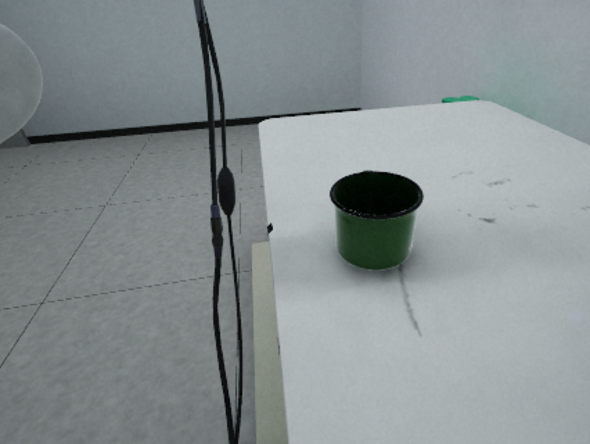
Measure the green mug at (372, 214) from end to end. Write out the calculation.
True span ≈ 11.5 cm
Edges: (361, 269), (381, 172)
Apparent span = √((381 − 361)² + (269 − 172)²) = 99 px
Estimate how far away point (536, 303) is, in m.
0.326
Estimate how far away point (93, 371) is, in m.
0.909
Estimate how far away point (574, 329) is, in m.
0.300
